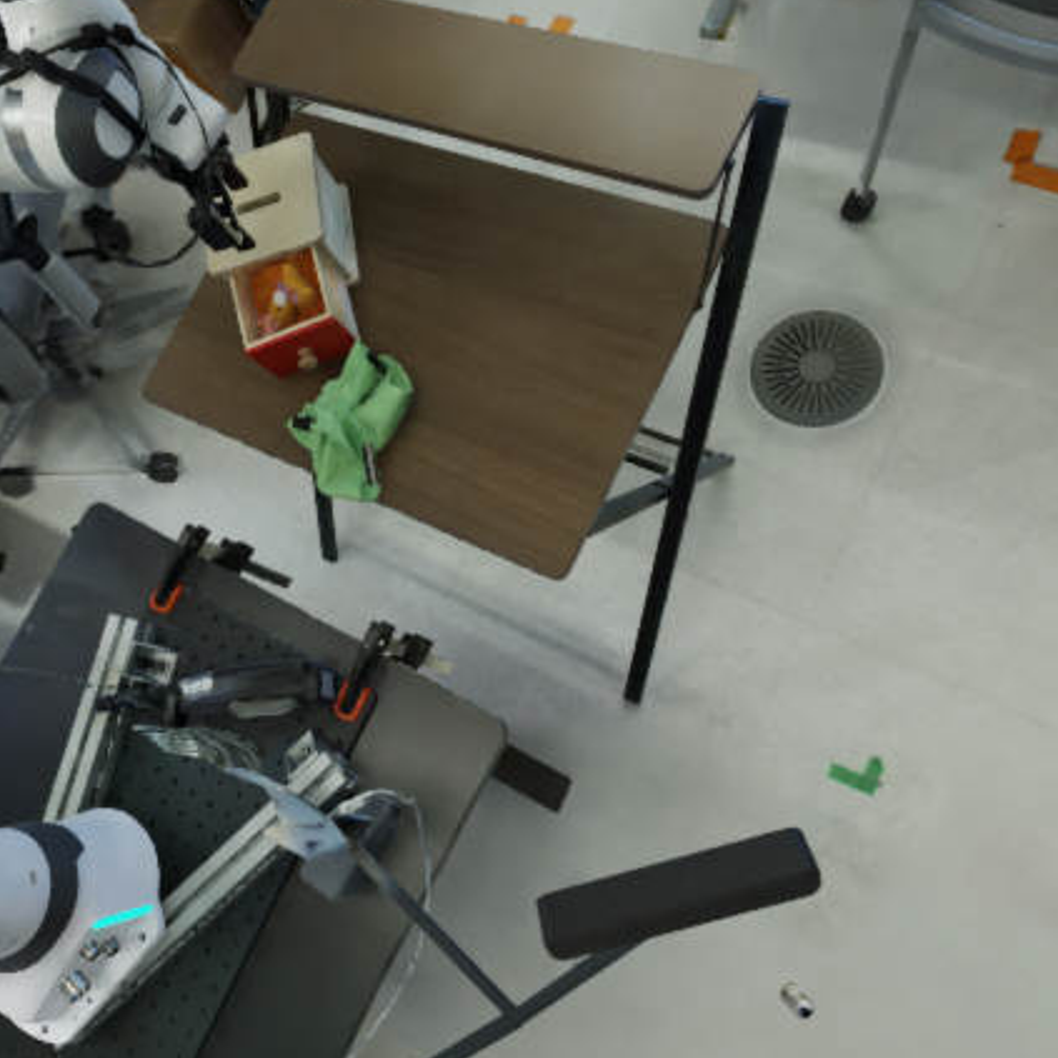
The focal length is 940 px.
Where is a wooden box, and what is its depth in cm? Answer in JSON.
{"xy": [288, 208], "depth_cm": 110.1}
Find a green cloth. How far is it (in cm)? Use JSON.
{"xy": [341, 443], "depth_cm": 107.3}
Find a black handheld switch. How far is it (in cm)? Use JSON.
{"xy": [286, 696], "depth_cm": 95.7}
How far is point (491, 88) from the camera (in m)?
1.043
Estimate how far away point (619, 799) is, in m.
1.611
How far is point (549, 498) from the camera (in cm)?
103.7
